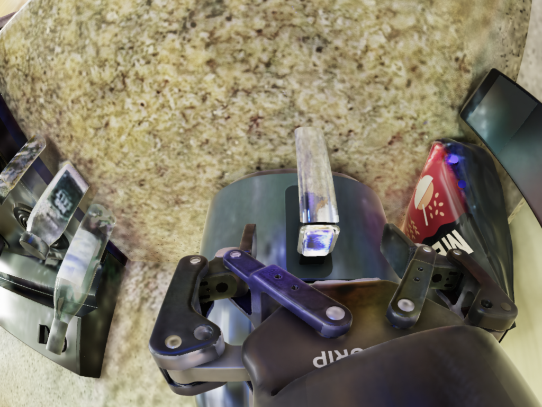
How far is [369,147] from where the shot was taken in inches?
12.10

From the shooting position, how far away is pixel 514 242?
0.25m

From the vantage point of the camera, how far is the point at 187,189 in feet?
1.24

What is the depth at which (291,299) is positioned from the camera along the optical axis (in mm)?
78

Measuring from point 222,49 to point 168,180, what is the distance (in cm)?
21.9

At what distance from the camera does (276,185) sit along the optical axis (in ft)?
0.98

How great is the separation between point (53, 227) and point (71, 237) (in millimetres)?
154

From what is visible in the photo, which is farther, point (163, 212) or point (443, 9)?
point (163, 212)

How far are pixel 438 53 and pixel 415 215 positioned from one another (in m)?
0.23

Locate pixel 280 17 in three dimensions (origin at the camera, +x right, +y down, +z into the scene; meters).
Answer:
(0.009, -0.180, 0.192)

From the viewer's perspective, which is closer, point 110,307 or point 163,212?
point 163,212

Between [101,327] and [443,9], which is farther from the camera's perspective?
[101,327]

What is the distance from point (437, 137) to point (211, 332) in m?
0.36

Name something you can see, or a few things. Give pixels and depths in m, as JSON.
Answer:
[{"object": "small jar", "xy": [36, 144], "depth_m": 0.266}, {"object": "clear bottle", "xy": [87, 233], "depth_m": 0.361}, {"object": "small container", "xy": [50, 230], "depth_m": 0.274}]

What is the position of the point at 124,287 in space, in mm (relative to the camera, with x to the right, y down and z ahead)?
(-378, 217, 535)

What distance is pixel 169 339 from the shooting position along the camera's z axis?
0.06 meters

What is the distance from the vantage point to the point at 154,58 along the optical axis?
0.720 ft

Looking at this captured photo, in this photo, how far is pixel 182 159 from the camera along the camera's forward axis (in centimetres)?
33.0
